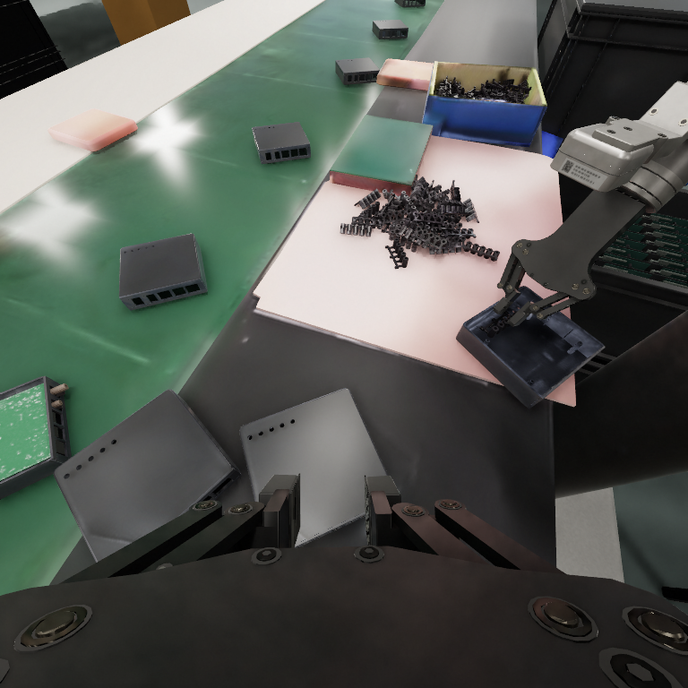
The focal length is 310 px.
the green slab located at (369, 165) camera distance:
54.4 cm.
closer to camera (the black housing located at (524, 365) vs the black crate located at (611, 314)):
The black housing.
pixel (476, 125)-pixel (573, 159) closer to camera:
Pixel (573, 159).
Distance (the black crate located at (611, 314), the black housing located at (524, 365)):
60.5 cm.
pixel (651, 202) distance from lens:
26.3 cm.
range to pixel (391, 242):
47.1 cm.
